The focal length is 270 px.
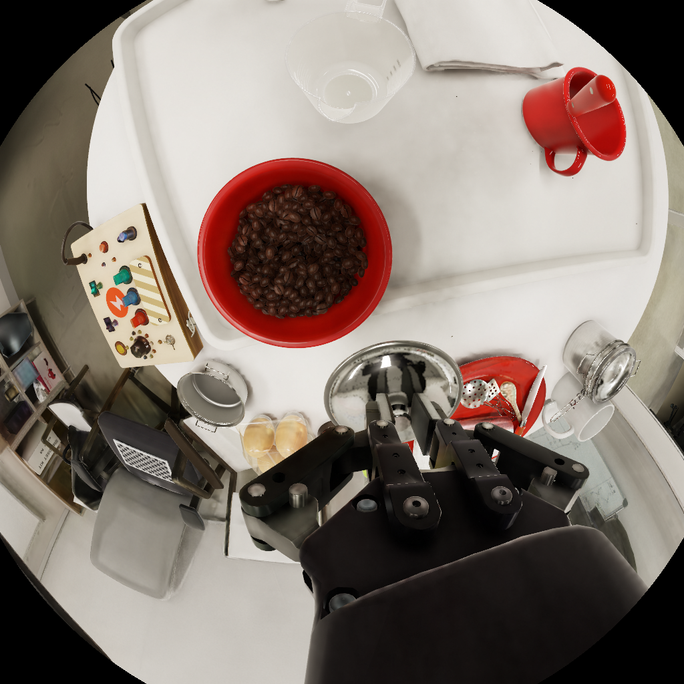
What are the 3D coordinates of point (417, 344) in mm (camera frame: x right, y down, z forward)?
(43, 1, 151)

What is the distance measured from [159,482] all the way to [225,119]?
1.49 metres

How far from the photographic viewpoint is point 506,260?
0.25 m

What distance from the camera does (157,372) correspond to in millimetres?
1289

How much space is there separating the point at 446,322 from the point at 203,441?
0.98m

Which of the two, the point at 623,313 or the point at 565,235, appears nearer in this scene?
the point at 565,235

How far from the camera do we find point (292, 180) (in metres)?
0.19

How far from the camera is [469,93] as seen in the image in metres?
0.16

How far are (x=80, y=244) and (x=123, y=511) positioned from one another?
1.35 m

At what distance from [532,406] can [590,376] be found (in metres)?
0.11

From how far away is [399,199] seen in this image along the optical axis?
8.94 inches

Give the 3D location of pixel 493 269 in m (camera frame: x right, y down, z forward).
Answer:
(0.163, -0.078, 0.254)

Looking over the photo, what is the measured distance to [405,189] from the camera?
222mm

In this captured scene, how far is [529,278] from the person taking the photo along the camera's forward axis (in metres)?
0.24

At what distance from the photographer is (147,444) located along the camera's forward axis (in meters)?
0.85

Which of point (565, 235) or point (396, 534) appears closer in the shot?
point (396, 534)

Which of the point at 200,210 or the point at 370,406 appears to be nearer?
the point at 370,406
